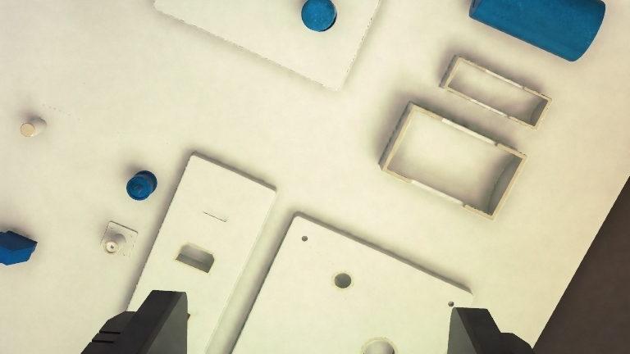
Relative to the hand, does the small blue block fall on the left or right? left
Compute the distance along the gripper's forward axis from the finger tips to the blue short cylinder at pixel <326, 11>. 20.4 cm
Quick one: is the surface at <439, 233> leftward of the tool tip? nope
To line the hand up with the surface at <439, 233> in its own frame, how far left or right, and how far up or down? right: 6.3 cm, down: 4.8 cm
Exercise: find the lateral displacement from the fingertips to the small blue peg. left: 10.2 cm
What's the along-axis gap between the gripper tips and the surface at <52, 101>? 25.4 cm
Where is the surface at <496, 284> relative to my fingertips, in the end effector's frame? right: 9.6 cm, down: 7.8 cm, forward: 25.4 cm
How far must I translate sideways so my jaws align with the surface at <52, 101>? left: 15.2 cm
